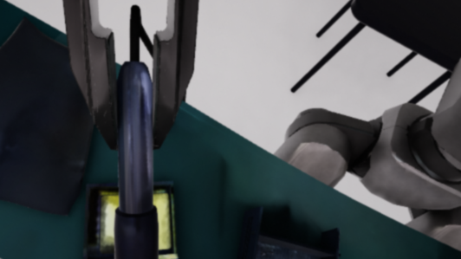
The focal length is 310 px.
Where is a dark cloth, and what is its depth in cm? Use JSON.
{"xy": [24, 132], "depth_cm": 27.5}
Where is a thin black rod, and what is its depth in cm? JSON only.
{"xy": [140, 30], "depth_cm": 15.4}
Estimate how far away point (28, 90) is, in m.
0.28
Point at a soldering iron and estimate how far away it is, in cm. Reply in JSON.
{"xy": [131, 89], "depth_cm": 13.1}
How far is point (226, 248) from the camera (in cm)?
28.3
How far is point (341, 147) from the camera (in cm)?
41.9
